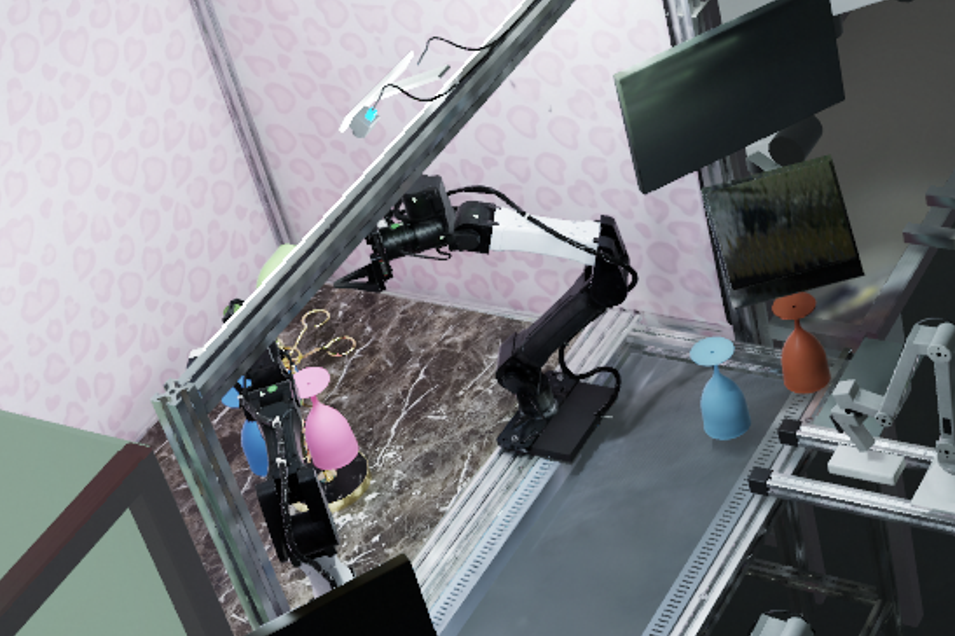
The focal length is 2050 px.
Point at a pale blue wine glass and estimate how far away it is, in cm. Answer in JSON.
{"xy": [723, 395], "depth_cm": 348.6}
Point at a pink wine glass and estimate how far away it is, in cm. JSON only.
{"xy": [329, 437], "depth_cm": 344.8}
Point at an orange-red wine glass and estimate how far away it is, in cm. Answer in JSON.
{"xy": [800, 352], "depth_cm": 353.4}
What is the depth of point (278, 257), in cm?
343.9
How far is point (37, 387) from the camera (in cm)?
371.8
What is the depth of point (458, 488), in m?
3.588
